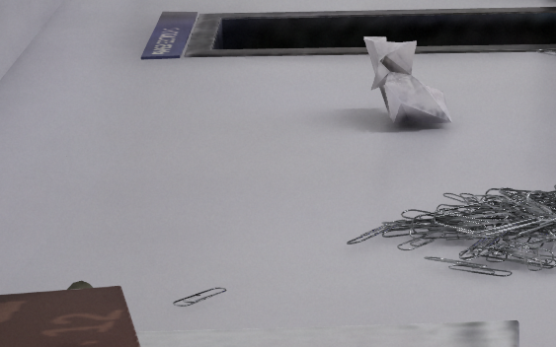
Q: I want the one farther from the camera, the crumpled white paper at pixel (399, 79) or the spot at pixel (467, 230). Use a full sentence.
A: Comparing the spot at pixel (467, 230) and the crumpled white paper at pixel (399, 79), the more distant object is the crumpled white paper at pixel (399, 79).
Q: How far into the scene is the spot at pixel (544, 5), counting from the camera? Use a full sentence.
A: The camera sees the spot at pixel (544, 5) at a depth of 1.96m.
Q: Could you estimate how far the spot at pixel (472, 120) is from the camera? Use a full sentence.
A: The distance between the lens and the spot at pixel (472, 120) is 1.58m.
